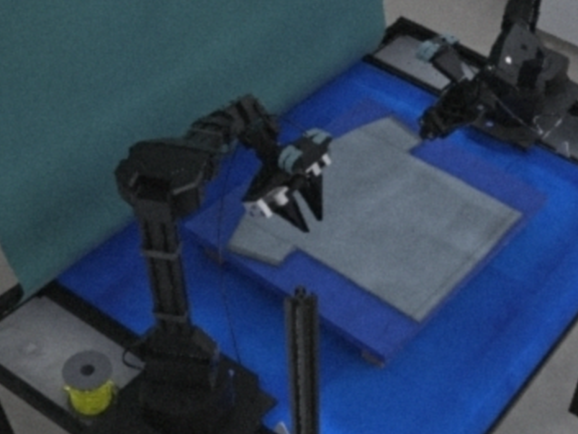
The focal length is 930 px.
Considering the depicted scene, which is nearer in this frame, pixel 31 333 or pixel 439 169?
pixel 31 333

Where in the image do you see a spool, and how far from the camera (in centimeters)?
(90, 374), 145.7 centimeters

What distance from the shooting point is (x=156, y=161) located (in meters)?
1.17

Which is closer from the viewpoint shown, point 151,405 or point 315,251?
point 151,405

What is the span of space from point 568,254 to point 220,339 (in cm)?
64.5

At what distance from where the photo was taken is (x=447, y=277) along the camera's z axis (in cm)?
154.4

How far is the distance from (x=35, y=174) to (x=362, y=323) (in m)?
0.53

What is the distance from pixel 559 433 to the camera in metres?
2.23

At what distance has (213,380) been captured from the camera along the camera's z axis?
53.87 inches

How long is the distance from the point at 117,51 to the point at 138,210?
0.45 metres

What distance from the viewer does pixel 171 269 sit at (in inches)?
48.27

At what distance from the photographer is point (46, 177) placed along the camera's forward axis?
1.51m

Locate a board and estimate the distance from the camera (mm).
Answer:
(334, 297), 1528 mm

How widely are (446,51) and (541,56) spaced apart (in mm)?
325

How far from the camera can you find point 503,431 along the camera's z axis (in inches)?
88.47

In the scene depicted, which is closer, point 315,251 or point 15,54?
point 15,54

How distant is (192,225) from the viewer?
165.3 centimetres

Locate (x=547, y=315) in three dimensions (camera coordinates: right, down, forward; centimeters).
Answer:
(44.7, 17.1, 157.4)

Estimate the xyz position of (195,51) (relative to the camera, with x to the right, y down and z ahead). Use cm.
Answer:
(-14.8, -27.6, 165.7)
